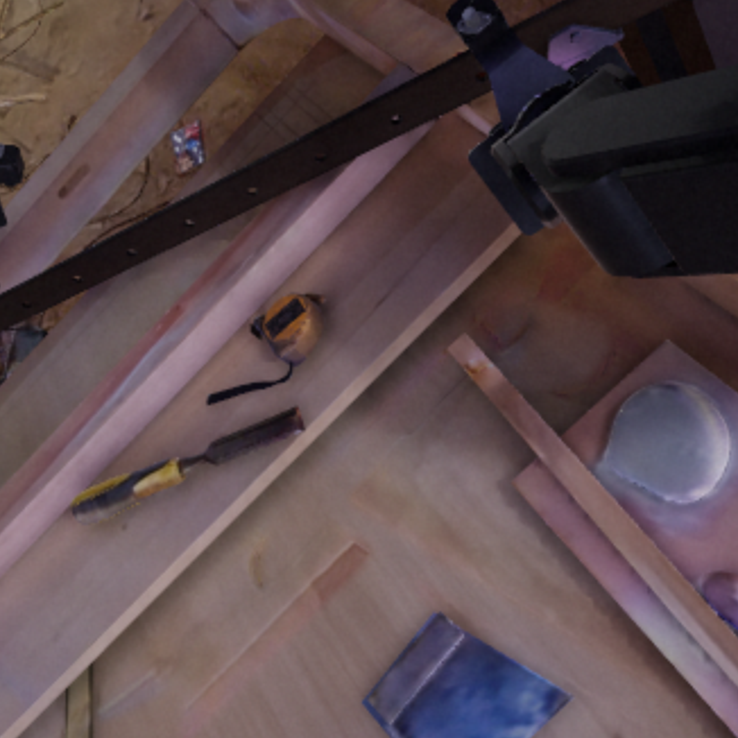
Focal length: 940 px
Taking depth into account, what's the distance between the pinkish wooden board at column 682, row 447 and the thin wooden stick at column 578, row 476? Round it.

0.07m

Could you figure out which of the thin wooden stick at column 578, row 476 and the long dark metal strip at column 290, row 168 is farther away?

the long dark metal strip

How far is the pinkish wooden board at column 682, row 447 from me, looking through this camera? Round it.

0.65m

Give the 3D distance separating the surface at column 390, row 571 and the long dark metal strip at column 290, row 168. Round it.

0.37m

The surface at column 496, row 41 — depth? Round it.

0.58m

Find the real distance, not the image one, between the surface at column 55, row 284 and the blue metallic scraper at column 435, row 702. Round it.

0.59m

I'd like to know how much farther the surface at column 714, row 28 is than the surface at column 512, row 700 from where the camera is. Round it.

0.18m

